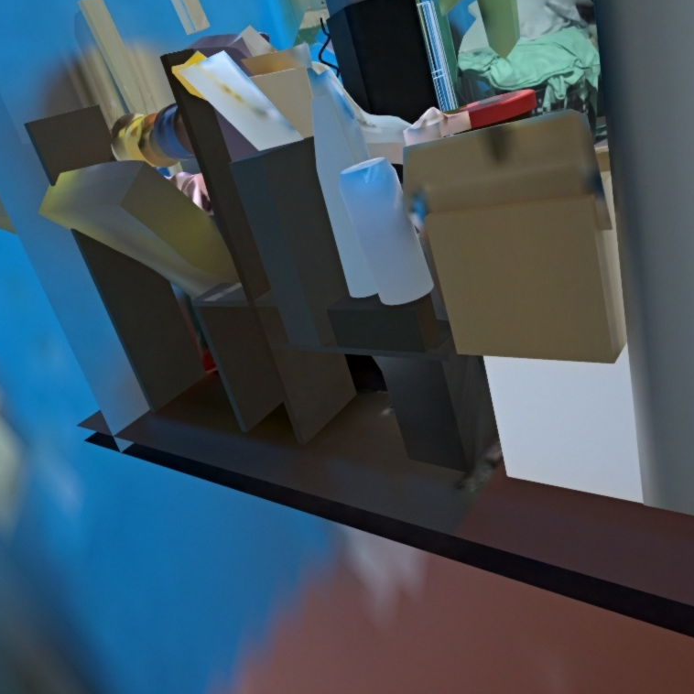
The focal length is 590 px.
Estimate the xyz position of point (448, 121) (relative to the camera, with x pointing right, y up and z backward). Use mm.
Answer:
(146, 326, -844)

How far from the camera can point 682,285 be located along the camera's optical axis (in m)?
0.693

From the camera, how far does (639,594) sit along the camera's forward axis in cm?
79.8

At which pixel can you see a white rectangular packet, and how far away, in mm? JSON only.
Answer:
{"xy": [208, 81], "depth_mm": 875}

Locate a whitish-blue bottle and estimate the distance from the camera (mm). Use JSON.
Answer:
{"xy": [386, 251], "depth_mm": 862}

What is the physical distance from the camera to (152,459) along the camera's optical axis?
4.661 ft

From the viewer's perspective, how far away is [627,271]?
71.9 cm

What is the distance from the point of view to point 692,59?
58.8 centimetres

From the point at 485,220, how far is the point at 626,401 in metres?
0.297

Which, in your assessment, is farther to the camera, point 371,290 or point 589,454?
point 371,290

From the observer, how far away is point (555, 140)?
66.1cm

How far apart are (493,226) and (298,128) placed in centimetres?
38.6

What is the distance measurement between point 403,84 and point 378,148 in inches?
12.64

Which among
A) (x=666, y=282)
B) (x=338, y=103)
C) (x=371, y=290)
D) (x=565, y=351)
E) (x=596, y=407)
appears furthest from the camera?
(x=371, y=290)

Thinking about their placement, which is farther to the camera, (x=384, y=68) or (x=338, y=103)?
(x=384, y=68)

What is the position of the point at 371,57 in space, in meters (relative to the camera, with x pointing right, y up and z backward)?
(0.052, 0.609, -1.207)

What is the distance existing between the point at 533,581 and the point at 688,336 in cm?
38.3

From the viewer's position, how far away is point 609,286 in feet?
2.382

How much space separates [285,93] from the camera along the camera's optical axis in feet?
3.013
